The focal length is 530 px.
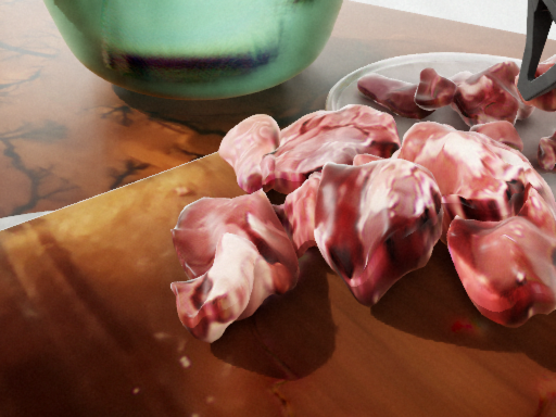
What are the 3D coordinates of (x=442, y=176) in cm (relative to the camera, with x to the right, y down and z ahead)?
(7.6, -1.5, 24.6)

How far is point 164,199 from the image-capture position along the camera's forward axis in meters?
0.305

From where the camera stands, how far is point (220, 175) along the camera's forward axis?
32.7cm

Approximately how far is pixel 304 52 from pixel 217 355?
0.960 ft

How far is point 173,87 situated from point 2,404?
276 millimetres

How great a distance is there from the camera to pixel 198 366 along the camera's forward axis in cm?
21.1

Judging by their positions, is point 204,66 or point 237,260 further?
point 204,66

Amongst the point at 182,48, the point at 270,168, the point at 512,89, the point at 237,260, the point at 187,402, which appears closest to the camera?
the point at 187,402

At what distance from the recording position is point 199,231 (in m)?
0.248

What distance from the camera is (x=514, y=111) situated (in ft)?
1.316

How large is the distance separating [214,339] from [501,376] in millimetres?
115

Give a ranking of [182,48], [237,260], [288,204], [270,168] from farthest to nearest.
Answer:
[182,48], [270,168], [288,204], [237,260]

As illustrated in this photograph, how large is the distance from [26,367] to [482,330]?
188 mm

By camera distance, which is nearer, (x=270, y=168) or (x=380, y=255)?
(x=380, y=255)

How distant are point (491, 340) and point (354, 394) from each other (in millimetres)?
67

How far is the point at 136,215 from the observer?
29.1 cm

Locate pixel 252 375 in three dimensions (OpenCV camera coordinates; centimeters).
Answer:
(-1.0, 6.5, 20.8)

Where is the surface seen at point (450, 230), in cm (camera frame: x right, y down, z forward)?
(7.0, 0.9, 21.8)

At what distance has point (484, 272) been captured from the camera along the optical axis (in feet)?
0.686

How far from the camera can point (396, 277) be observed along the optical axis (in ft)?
0.739

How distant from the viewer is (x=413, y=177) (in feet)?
0.738

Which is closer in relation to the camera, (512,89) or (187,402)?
(187,402)

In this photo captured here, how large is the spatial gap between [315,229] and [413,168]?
0.050m
